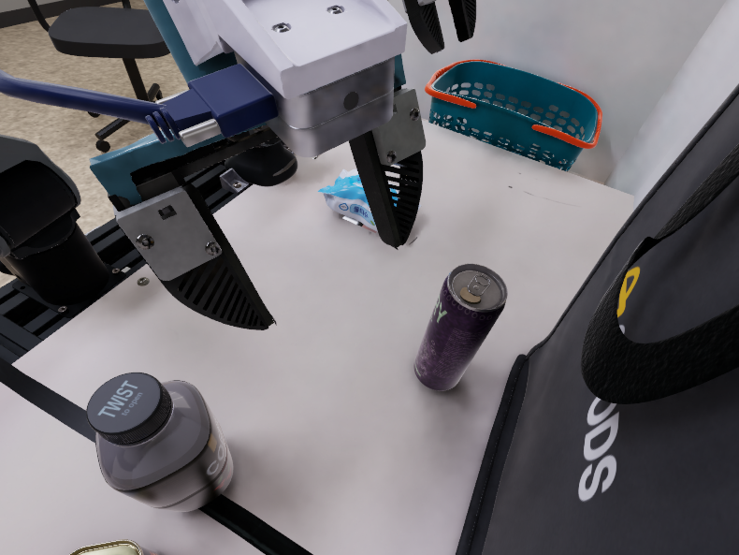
what is the distance from camera to the point at (565, 344) minus the distance to the bottle at (203, 474)
Tell me briefly.
Around 5.6 cm, I think.
Give me the range from the camera to the purple can at (464, 294). Tell me briefly.
31.5 cm.
Estimate the distance from the camera to the teal basket at (529, 87). Tell me briefly.
Somewhere near 92.7 cm.
I need to know if the point at (464, 57) is closer than 200 cm to the camera.
yes
What's the distance to the point at (724, 453) from the camera position? Tell me briefly.
I'd estimate 11.2 cm.
What's the distance from my viewpoint to the point at (408, 431)? Tell me briefly.
Roughly 38.5 cm from the viewpoint.
closer to camera: the point at (76, 474) or the point at (595, 150)? Tell me briefly.
That's the point at (76, 474).
